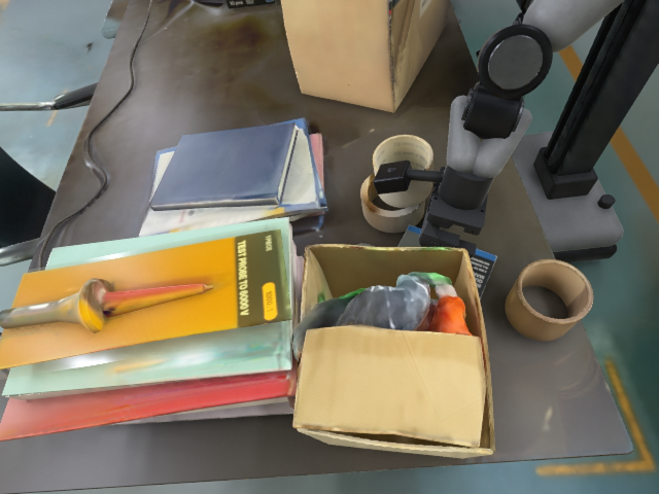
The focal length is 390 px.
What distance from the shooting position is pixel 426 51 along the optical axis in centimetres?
82.7

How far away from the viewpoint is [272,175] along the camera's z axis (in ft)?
2.161

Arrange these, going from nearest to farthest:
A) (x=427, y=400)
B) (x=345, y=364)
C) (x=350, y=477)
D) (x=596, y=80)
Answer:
(x=427, y=400) < (x=345, y=364) < (x=596, y=80) < (x=350, y=477)

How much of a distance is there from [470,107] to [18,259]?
1.001m

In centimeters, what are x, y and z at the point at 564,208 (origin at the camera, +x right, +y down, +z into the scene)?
(75.0, -12.3, 125.3)

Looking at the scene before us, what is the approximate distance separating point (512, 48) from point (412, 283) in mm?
242

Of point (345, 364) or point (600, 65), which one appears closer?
point (345, 364)

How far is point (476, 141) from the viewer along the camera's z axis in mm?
439

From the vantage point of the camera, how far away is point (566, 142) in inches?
43.63

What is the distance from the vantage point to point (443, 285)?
434 millimetres

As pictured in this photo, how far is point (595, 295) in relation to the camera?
4.247 feet

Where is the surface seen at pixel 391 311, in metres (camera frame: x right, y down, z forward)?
(0.064, 0.066, 0.402)

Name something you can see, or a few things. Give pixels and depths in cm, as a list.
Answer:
- tan cardboard box (351, 376): 37.3 cm
- navy blue notebook (234, 177): 67.7 cm
- tape roll (565, 287): 52.8 cm
- red folder (49, 415): 43.4 cm

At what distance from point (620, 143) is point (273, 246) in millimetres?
1717

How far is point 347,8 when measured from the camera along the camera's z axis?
0.640 meters

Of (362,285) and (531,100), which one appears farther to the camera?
(531,100)

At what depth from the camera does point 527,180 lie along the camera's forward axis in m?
1.326

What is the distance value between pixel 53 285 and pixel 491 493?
116.8 cm
